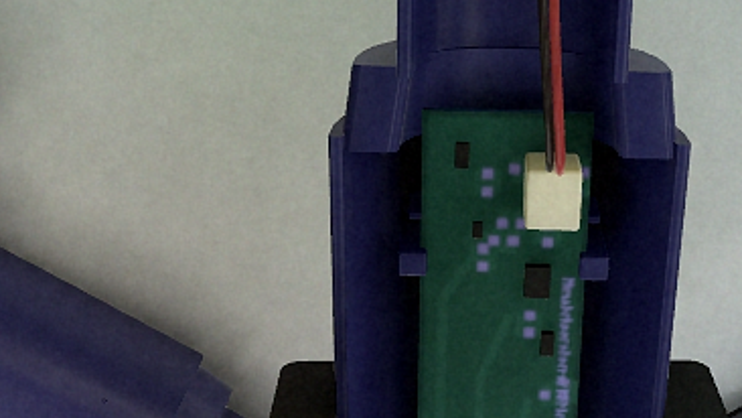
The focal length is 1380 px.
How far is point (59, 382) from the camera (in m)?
0.24
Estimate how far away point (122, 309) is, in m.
0.25
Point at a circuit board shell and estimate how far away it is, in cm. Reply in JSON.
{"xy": [477, 343], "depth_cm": 16.2}
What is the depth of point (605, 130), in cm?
15.3
